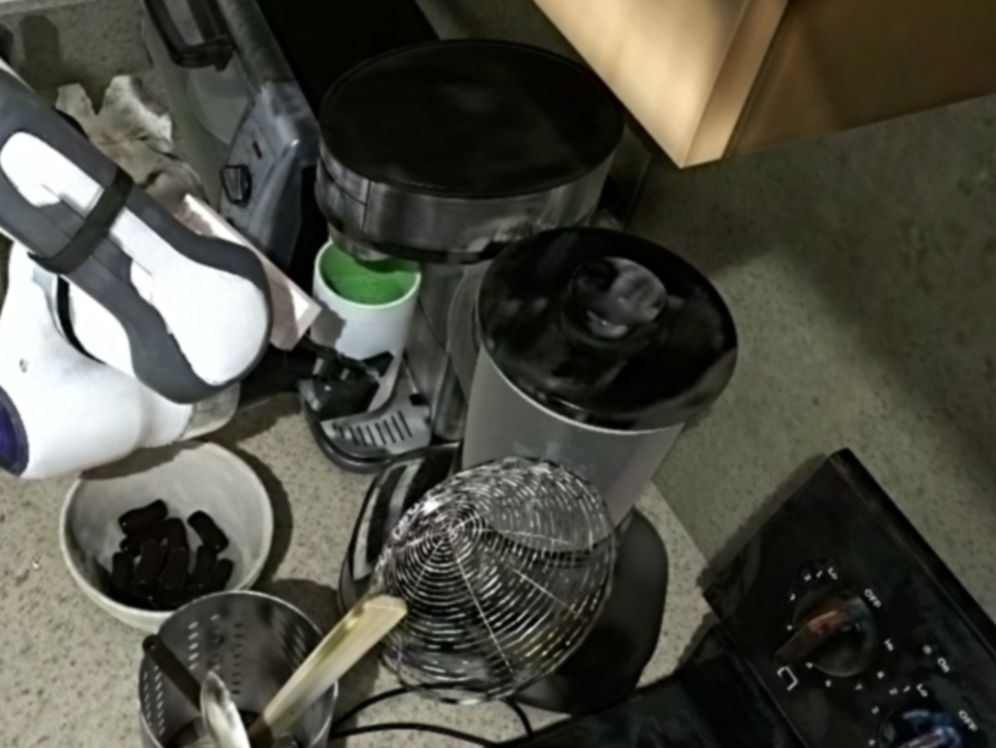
[request] Set the gripper width for the blender seen at (611, 297): how wide is it?
(A) 7 centimetres
(B) 15 centimetres
(C) 33 centimetres
[reply] (B) 15 centimetres
[request] From the camera, how far is the blender seen at (611, 297)?
(A) 32 centimetres
(B) 69 centimetres
(C) 328 centimetres
(D) 151 centimetres
[reply] (B) 69 centimetres
